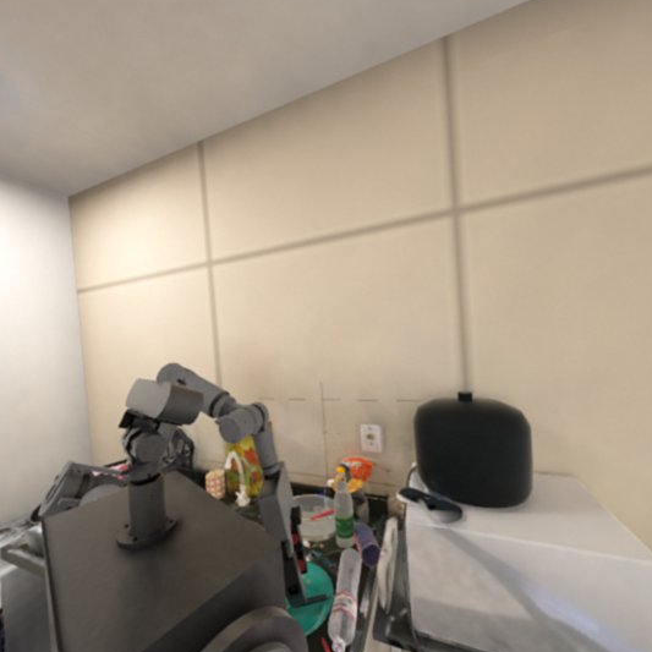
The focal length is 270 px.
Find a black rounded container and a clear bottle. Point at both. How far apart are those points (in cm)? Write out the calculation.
Black rounded container: pixel (481, 467), depth ≈ 68.1 cm
Clear bottle: pixel (346, 581), depth ≈ 70.9 cm
Difference across the image ≈ 45.9 cm
Depth difference = 70.9 - 68.1 = 2.8 cm
Total distance = √(difference across the image² + depth difference²) = √(45.9² + 2.8²) = 46.0 cm
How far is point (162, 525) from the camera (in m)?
0.343
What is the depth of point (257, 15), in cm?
82.3
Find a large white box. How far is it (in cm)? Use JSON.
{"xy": [526, 579], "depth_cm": 58.4}
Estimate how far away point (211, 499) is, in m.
0.410
